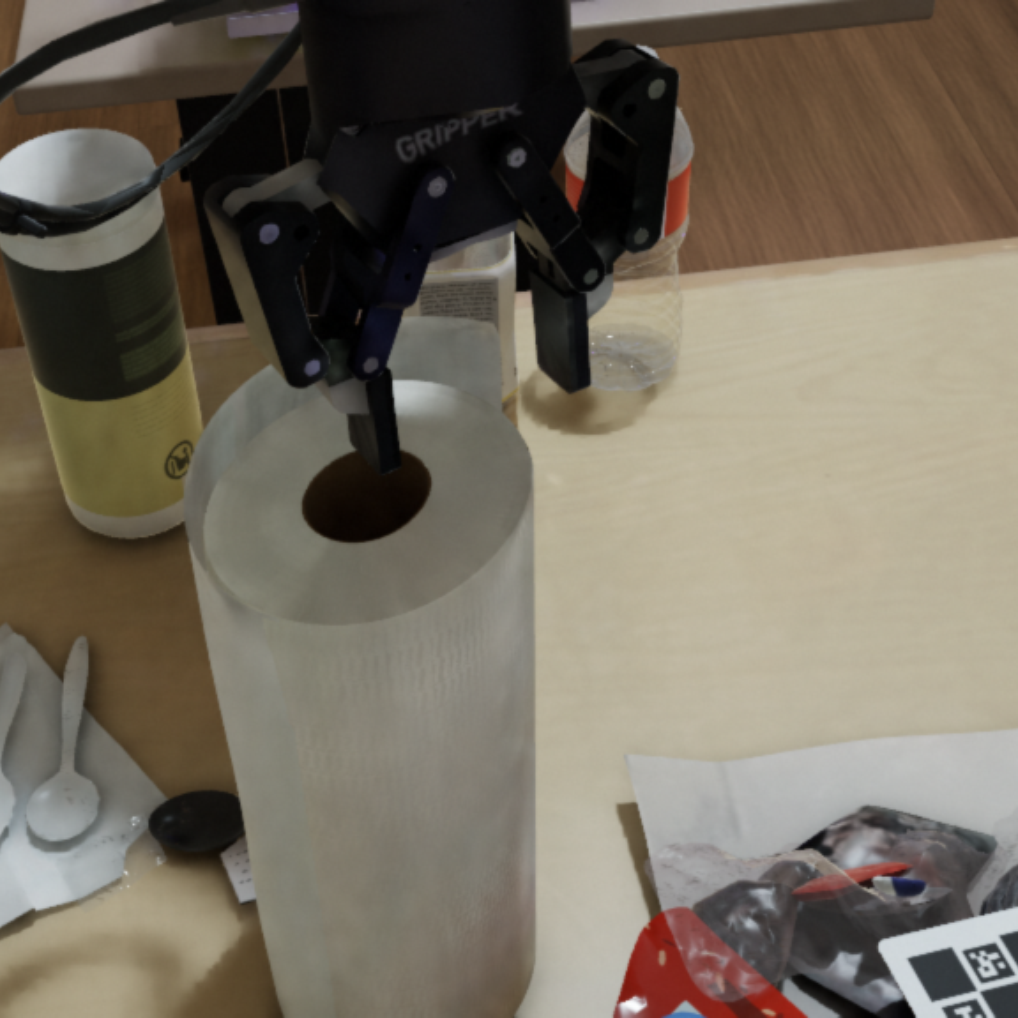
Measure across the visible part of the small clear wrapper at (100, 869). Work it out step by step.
Real span ~ 4.5 cm
Edge pixels: (69, 887), (155, 839)
Span in pixels = sqrt((155 - 69)**2 + (887 - 839)**2) = 98 px
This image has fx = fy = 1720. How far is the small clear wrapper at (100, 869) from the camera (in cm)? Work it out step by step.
Depth = focal length * real span / span in pixels = 1720 * 4.5 / 98 = 79.0 cm
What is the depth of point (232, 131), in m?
1.33
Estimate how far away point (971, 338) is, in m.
1.00
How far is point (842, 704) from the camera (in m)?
0.82
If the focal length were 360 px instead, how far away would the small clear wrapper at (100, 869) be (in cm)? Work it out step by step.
Depth = focal length * real span / span in pixels = 360 * 4.5 / 98 = 16.5 cm
